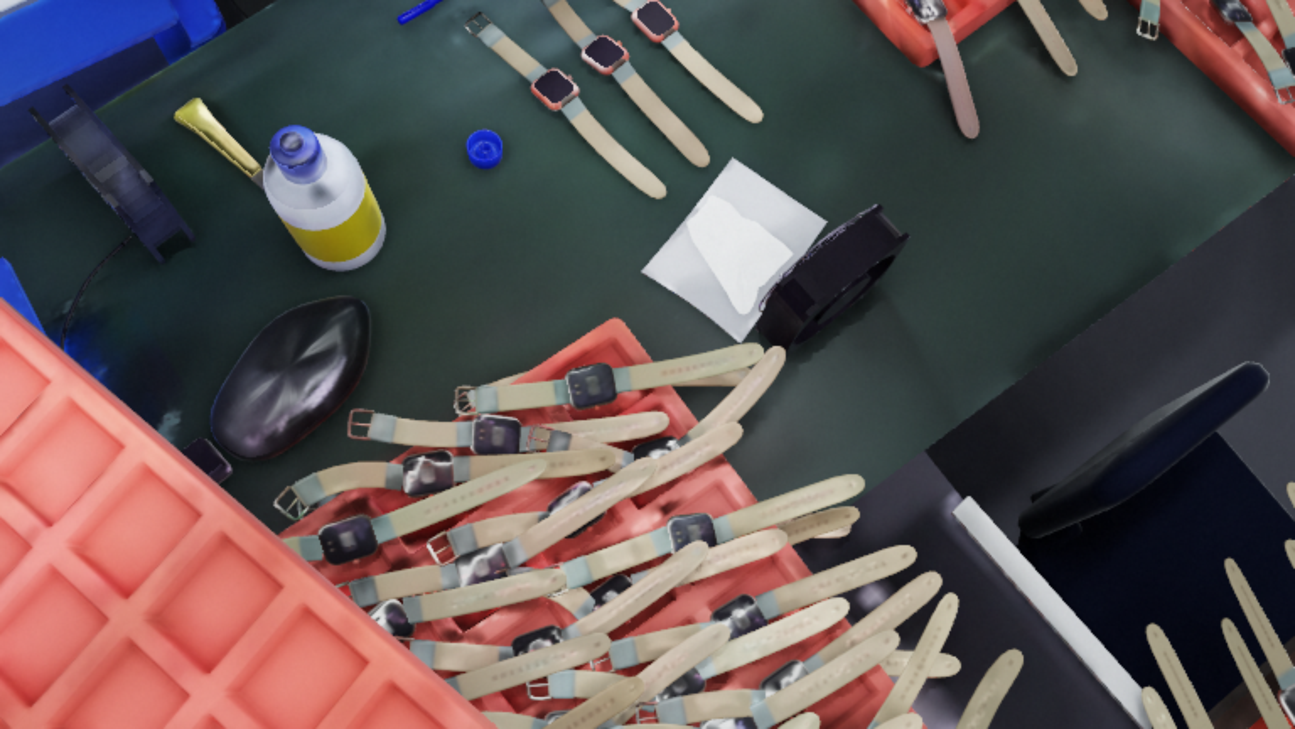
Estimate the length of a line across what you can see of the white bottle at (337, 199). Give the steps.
True size ≈ 7.8 cm
Edges: (285, 225), (368, 184)
Size in the image = sqrt((368 - 285)^2 + (225 - 184)^2) = 93 px
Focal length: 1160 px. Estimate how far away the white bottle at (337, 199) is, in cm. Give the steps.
Distance = focal length * true size / size in the image = 1160 * 7.8 / 93 = 97.3 cm
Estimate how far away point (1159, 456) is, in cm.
107.7
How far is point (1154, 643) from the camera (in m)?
0.988
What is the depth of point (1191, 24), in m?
1.170
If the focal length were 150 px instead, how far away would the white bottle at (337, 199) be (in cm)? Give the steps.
Distance = focal length * true size / size in the image = 150 * 7.8 / 93 = 12.6 cm
